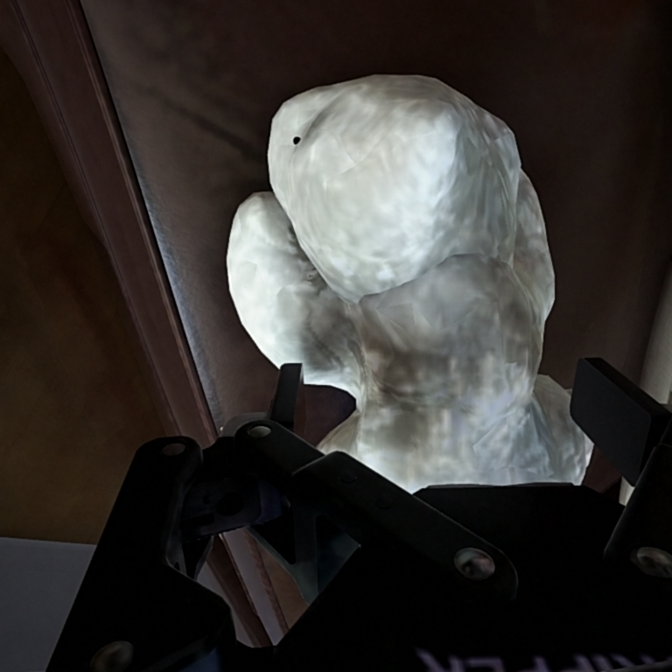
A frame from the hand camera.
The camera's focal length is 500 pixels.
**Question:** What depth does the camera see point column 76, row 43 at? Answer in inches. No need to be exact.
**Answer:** About 7in.

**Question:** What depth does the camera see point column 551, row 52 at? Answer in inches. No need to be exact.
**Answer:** About 9in.

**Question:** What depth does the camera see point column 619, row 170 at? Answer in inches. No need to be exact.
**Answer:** About 10in.

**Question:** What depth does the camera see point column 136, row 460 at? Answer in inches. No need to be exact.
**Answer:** About 4in.

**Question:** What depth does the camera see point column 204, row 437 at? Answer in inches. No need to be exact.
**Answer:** About 9in.

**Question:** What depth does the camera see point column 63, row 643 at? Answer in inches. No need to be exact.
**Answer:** About 3in.

